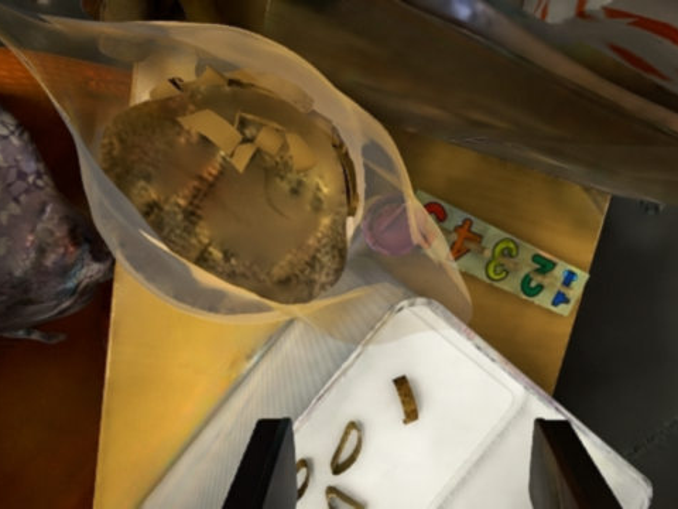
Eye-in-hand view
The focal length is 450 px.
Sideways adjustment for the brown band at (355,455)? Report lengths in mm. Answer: left 37 mm
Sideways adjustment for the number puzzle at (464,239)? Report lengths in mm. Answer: right 65 mm
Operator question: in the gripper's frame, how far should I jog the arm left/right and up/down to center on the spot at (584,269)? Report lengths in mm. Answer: right 201 mm, down 76 mm
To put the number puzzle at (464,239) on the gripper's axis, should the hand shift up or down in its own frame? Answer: down
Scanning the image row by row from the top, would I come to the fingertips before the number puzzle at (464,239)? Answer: no
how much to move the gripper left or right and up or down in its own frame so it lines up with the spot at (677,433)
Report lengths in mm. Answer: right 271 mm, down 212 mm
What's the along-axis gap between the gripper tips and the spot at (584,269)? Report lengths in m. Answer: 0.367 m
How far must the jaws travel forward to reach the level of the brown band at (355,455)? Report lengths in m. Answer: 0.282 m
